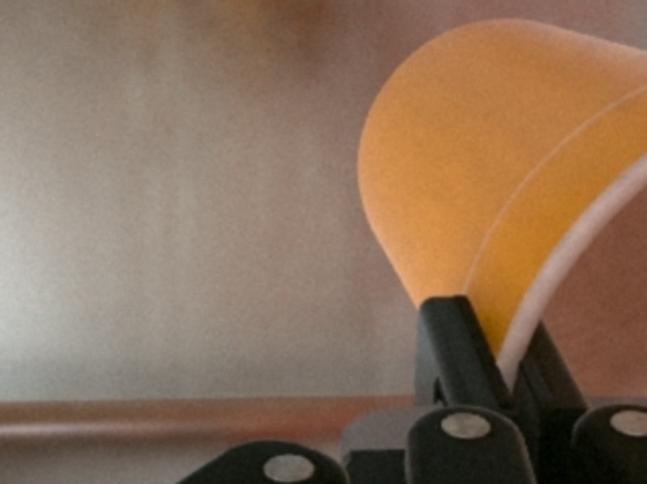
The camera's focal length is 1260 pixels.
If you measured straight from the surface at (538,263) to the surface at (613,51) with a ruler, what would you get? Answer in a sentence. The 3D distance between the surface at (538,263) and the surface at (613,51) comes to 6.7 cm.
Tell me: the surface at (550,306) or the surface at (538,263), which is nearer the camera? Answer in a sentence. Between the surface at (550,306) and the surface at (538,263), the one that comes first in depth is the surface at (538,263).
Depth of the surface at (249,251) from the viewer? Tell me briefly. The depth of the surface at (249,251) is 35.8 cm.
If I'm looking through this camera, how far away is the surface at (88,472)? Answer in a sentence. The picture puts the surface at (88,472) at a depth of 35.5 cm.
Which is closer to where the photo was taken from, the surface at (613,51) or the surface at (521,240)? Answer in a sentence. Weighing the surface at (613,51) against the surface at (521,240) for camera distance, the nearer is the surface at (521,240).
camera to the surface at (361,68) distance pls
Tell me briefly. The depth of the surface at (361,68) is 34.7 cm.
